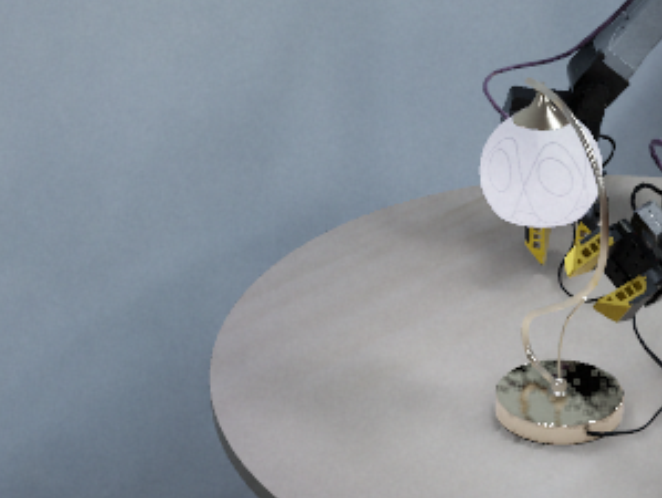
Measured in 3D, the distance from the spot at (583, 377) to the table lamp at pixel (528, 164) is 0.3 m.
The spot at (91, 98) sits 3.4 m from the camera.
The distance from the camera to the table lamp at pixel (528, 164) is 2.8 m.
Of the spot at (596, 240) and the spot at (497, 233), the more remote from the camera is the spot at (497, 233).
